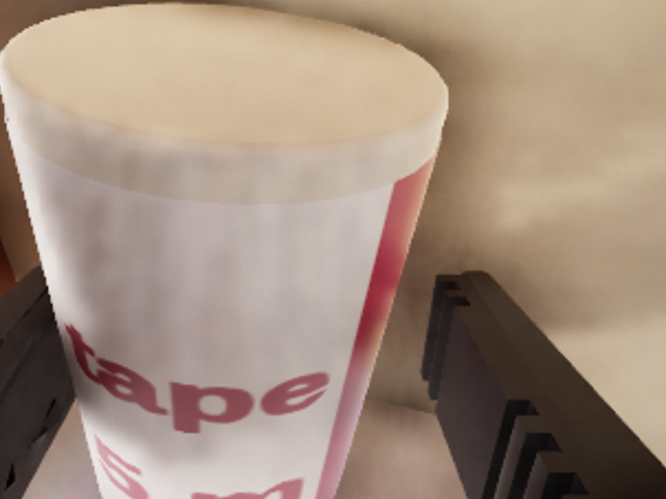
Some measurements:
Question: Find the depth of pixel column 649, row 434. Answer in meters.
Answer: Roughly 0.087 meters.

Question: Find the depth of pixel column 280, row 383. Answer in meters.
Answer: Roughly 0.047 meters.

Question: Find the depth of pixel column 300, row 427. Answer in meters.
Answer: Roughly 0.053 meters.

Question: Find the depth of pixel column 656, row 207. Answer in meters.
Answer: Roughly 0.066 meters.

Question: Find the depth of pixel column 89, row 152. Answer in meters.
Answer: Roughly 0.033 meters.

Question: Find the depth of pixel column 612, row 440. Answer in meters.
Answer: Roughly 0.043 meters.

